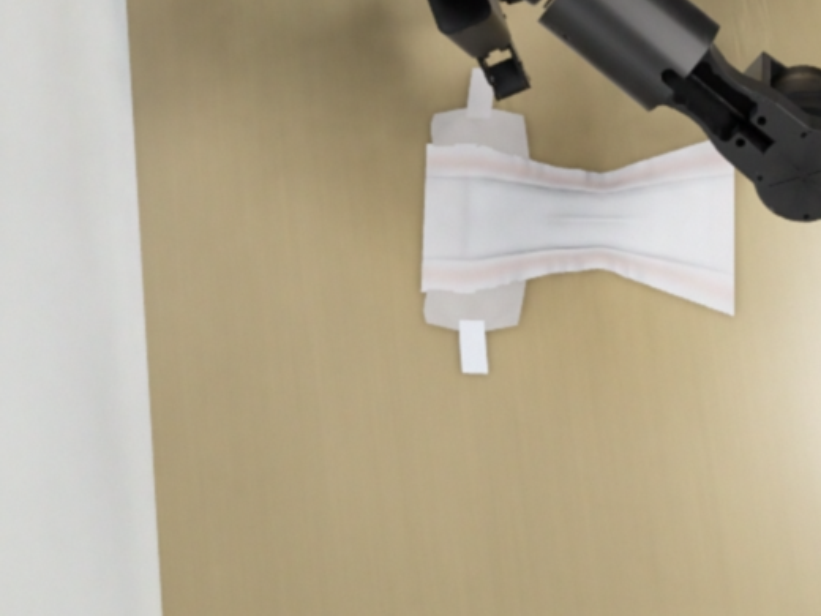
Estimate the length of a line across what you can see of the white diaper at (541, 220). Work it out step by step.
Physical size ≈ 31.9 cm
Edge pixels: (424, 220), (733, 220)
Size in the image = 733 - 424 = 309 px
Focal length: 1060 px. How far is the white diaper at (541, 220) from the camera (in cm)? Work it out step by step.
Distance from the camera = focal length · physical size / size in the image = 1060 · 31.9 / 309 = 109.4 cm
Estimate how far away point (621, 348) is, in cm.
107.9
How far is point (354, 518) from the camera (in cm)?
107.3
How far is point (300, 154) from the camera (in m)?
1.126
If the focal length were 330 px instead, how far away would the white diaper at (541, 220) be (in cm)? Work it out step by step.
Distance from the camera = focal length · physical size / size in the image = 330 · 31.9 / 309 = 34.1 cm
